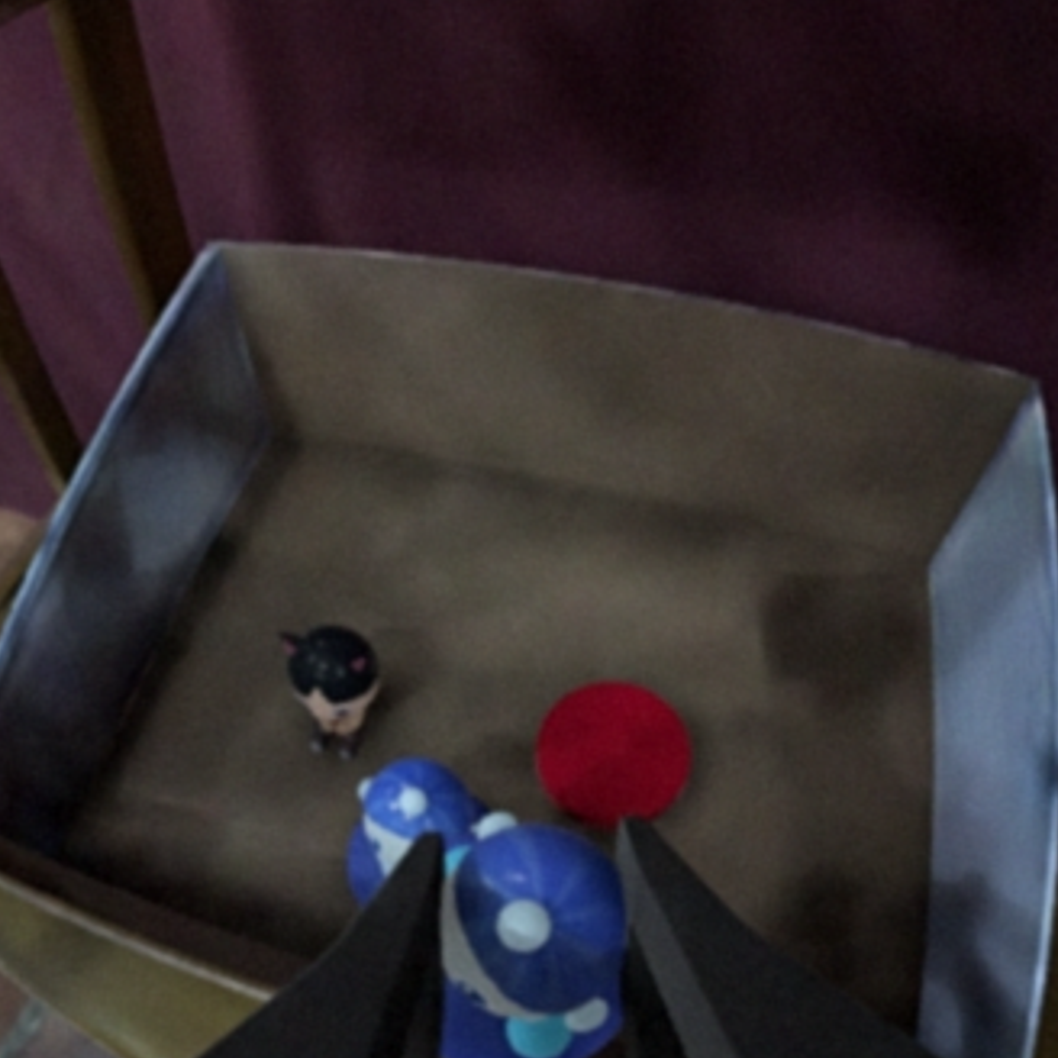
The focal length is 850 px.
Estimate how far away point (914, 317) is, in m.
0.240
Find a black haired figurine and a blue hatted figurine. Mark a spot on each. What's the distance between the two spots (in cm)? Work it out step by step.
Black haired figurine: pixel (314, 656), depth ≈ 21.9 cm
Blue hatted figurine: pixel (517, 991), depth ≈ 9.5 cm
Offset in the image plane ≈ 5.8 cm
Depth offset = 21.9 - 9.5 = 12.4 cm
Straight-line distance = sqrt(offset in the image plane^2 + depth offset^2) = sqrt(5.8^2 + 12.4^2) = 13.7 cm
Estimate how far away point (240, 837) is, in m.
0.233
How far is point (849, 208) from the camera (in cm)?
22.4
